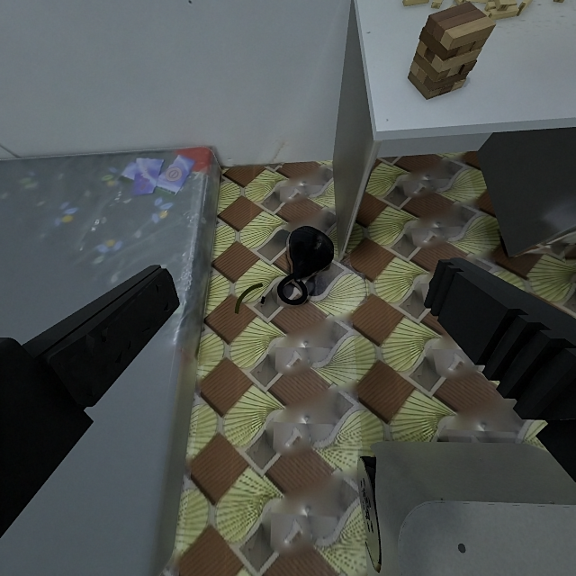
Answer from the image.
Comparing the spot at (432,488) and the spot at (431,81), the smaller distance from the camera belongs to the spot at (431,81).
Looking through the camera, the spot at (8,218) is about 90.1 cm away.
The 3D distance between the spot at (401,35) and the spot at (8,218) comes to 151.5 cm.
